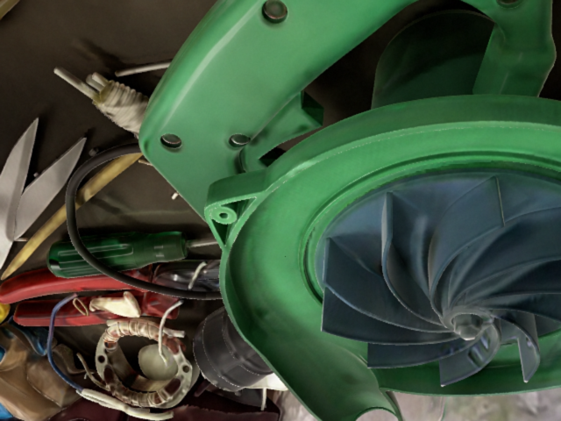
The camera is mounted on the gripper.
The stator at <173, 369> appears at a camera distance of 50.7 cm.
From the lens, point <550, 166> is about 19.7 cm away.
The thin white rod at <127, 71> sits 33.1 cm from the camera.
The camera sees the black power cord at <96, 162> at a depth of 36.8 cm.
